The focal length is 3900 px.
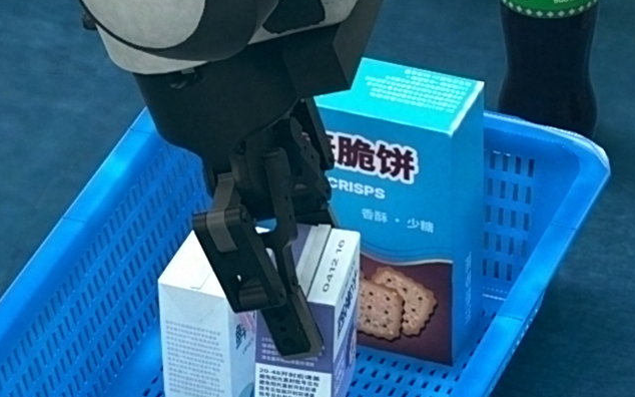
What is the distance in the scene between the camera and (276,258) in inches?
72.31

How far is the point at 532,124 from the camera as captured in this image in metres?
2.196

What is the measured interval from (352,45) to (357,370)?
17.23 inches

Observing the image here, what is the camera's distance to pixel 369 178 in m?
2.128

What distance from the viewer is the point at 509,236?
221.7cm

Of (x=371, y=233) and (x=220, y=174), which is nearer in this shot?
(x=220, y=174)

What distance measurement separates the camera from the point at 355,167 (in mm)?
2127

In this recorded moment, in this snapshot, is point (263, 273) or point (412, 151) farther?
point (412, 151)

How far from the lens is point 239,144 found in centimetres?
181.4

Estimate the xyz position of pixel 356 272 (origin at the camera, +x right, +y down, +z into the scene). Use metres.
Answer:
(0.019, 0.036, 1.906)

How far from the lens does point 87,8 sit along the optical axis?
65.22 inches

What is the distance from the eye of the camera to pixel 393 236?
2.145m

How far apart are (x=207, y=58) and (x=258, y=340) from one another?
0.249 m

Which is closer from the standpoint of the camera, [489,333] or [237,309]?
[237,309]

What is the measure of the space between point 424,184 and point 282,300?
304mm

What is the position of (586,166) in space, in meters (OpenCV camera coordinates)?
(0.149, -0.017, 2.163)

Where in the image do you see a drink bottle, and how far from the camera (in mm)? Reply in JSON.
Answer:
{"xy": [552, 88], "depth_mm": 2309}

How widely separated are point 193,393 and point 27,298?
11.0cm
